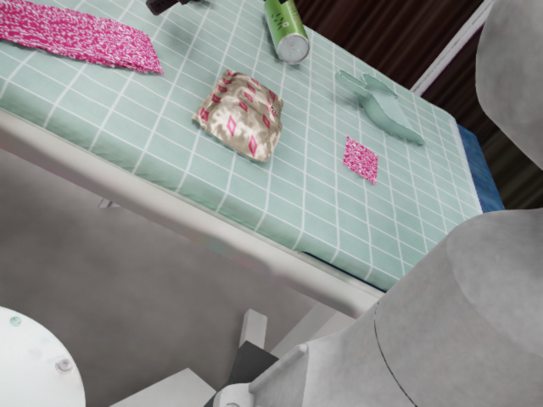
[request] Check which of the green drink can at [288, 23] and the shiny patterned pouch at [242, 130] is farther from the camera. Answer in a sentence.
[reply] Ranking the green drink can at [288, 23] and the shiny patterned pouch at [242, 130] by depth, the farther comes out as the green drink can.
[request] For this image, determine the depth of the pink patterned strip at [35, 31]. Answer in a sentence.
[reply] Measured from the camera, the pink patterned strip at [35, 31] is 25.2 in away.
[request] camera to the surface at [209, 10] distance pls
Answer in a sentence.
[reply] Relative to the camera, the surface at [209, 10] sits at a depth of 37.2 in.
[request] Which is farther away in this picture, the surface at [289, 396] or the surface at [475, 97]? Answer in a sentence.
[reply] Of the surface at [289, 396] and the surface at [475, 97], the more distant from the viewpoint is the surface at [475, 97].
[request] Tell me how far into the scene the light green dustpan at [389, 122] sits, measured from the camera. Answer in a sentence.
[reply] The light green dustpan at [389, 122] is at a depth of 37.9 in.
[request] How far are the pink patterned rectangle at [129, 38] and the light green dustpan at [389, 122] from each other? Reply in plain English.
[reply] Straight-line distance, the pink patterned rectangle at [129, 38] to the light green dustpan at [389, 122]: 17.1 in.
